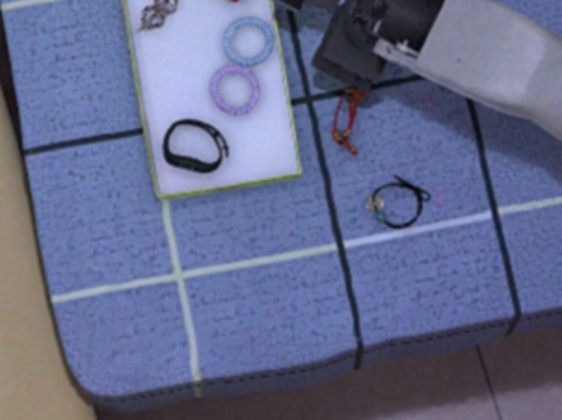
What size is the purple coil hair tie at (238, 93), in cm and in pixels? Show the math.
Physical size ~ 5.6 cm
Edge pixels: (216, 70), (252, 107)
Apparent size = sqrt((252 - 216)**2 + (107 - 70)**2) = 52 px
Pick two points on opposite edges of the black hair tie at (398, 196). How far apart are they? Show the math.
Physical size ~ 5.2 cm
Edge pixels: (382, 222), (409, 182)
Apparent size = sqrt((409 - 382)**2 + (222 - 182)**2) = 48 px
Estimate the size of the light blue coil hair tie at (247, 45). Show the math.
Physical size ~ 5.4 cm
Edge pixels: (247, 16), (247, 66)
Apparent size = 66 - 16 = 50 px
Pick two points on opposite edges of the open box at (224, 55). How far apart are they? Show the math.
Physical size ~ 15.8 cm
Edge pixels: (134, 70), (280, 46)
Apparent size = sqrt((280 - 134)**2 + (70 - 46)**2) = 148 px
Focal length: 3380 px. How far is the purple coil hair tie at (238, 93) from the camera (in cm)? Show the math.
Distance = focal length * physical size / apparent size = 3380 * 5.6 / 52 = 364.0 cm
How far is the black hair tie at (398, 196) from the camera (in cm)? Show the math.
Distance = focal length * physical size / apparent size = 3380 * 5.2 / 48 = 366.2 cm
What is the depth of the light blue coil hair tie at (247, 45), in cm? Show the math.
Distance = focal length * physical size / apparent size = 3380 * 5.4 / 50 = 365.0 cm
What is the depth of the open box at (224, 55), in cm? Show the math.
Distance = focal length * physical size / apparent size = 3380 * 15.8 / 148 = 360.8 cm
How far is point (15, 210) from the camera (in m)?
3.650
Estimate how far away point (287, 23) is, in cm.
361.8
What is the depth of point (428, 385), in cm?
400.5
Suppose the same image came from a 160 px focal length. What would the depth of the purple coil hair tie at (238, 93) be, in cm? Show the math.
Distance = focal length * physical size / apparent size = 160 * 5.6 / 52 = 17.2 cm
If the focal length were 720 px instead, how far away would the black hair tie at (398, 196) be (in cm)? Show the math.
Distance = focal length * physical size / apparent size = 720 * 5.2 / 48 = 78.0 cm
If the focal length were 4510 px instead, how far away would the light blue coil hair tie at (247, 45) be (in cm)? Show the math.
Distance = focal length * physical size / apparent size = 4510 * 5.4 / 50 = 487.1 cm
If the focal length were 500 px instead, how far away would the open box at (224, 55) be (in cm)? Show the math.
Distance = focal length * physical size / apparent size = 500 * 15.8 / 148 = 53.4 cm
